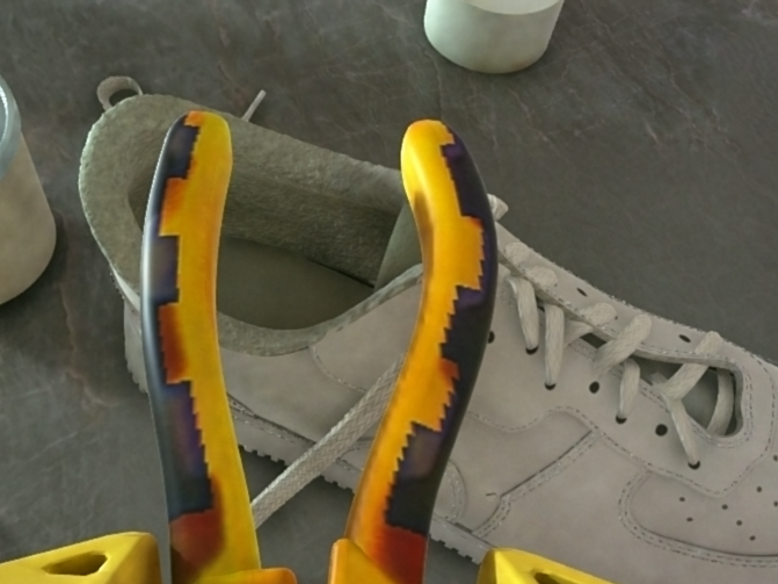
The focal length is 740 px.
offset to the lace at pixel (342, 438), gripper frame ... 2 mm right; 52 mm down; 106 mm forward
